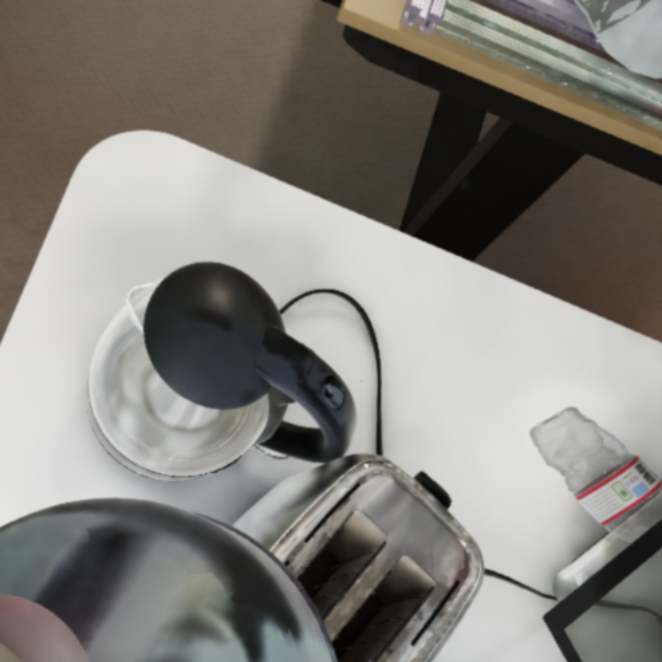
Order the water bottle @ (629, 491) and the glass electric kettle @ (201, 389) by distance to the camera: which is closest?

the glass electric kettle

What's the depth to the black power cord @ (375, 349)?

That's 1.19 m.

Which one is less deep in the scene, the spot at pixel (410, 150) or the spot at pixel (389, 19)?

Closer: the spot at pixel (389, 19)

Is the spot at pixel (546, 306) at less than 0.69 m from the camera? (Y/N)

N

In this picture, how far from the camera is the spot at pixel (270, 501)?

Approximately 1.04 m.

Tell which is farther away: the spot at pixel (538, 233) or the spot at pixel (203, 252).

The spot at pixel (538, 233) lies farther out.

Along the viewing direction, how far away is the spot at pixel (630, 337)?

The camera is 1.29 m from the spot at pixel (630, 337).

